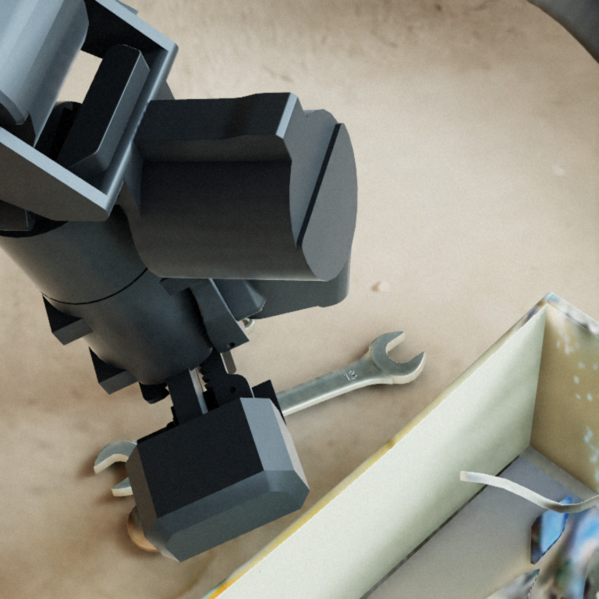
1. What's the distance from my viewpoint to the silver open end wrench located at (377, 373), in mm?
733 millimeters
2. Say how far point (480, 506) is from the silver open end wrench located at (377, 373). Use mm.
84 millimeters
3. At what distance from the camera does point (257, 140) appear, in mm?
510 millimeters
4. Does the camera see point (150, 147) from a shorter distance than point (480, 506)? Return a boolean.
true
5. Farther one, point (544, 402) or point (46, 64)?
point (544, 402)
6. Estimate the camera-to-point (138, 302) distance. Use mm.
591 millimeters
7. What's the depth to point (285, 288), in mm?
617 millimeters
